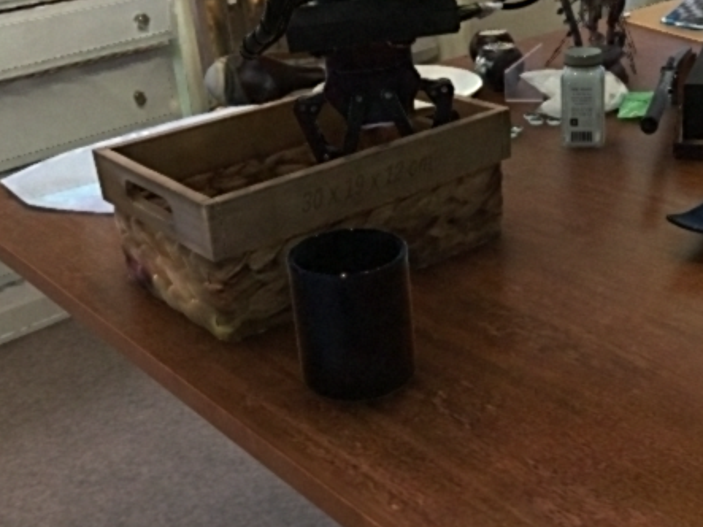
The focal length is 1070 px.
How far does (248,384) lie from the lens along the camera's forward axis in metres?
0.774

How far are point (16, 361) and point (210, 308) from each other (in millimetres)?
1954

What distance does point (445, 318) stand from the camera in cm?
83.6

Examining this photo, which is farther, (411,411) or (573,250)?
(573,250)

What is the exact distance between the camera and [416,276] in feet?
2.984

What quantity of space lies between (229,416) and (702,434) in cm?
31.2

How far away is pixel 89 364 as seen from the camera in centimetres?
259.7

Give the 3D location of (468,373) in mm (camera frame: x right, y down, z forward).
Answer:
(84, 78, 756)

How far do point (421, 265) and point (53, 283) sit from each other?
32.3cm

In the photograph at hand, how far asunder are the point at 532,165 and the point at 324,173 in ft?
1.230

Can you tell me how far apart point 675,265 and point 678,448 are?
26.7cm

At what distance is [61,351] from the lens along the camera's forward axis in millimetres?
2675

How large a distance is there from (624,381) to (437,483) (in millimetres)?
165

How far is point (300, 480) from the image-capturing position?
67.9cm

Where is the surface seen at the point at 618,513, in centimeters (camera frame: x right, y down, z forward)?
(15.1, 14.1, 60.0)

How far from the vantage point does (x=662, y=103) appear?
3.666 ft

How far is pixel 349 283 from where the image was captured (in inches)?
27.39

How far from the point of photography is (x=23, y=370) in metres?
2.606

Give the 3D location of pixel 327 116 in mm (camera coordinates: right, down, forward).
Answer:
(-22, -142, 1039)
